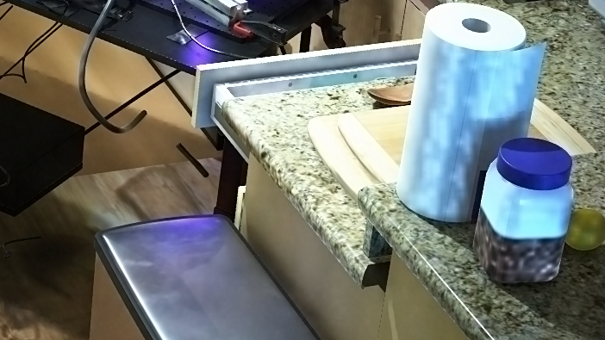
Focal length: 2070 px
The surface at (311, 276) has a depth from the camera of 3.29 meters.
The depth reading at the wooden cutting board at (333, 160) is 3.26 meters.
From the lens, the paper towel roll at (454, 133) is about 2.87 meters away.
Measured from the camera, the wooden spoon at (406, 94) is 3.48 meters away.
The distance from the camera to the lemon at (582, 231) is 2.89 meters.
